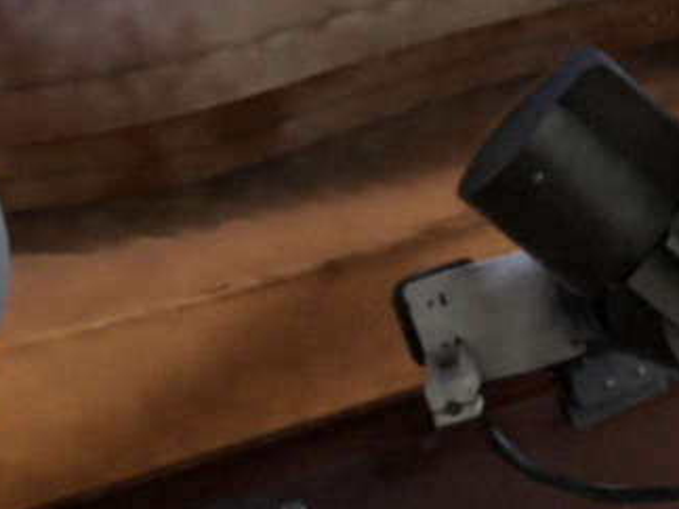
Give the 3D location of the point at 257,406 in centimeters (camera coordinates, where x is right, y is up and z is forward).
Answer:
(-4.1, -7.7, 50.2)

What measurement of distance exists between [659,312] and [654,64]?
26.31 inches

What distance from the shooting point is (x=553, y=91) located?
0.334 meters

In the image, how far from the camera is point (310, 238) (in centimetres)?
55.3

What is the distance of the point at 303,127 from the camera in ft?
2.850

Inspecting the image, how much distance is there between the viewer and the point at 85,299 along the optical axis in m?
0.523

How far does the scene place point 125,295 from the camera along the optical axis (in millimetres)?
512

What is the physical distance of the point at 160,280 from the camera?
53.1 cm

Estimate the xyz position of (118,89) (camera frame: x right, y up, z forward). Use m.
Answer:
(-0.160, 0.121, 0.729)

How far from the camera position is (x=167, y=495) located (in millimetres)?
534

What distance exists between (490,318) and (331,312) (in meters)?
0.098

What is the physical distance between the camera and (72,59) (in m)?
0.706

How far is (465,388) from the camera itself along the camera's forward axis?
413 mm

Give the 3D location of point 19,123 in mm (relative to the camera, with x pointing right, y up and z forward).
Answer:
(-232, 97, 738)
